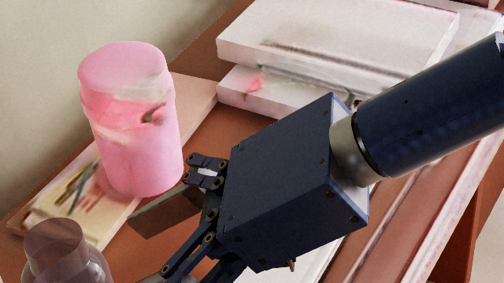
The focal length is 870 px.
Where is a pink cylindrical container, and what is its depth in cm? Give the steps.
Pixel: (146, 109)
Edges: (110, 43), (160, 193)
Apparent size = sqrt((160 - 110)**2 + (193 - 43)**2) = 158 px
Actual size ~ 14.2 cm
Distance = focal length * actual size / apparent size = 870 * 14.2 / 158 = 78.2 cm
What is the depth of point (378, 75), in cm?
84.8
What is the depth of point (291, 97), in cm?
86.8
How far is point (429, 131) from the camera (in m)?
0.462
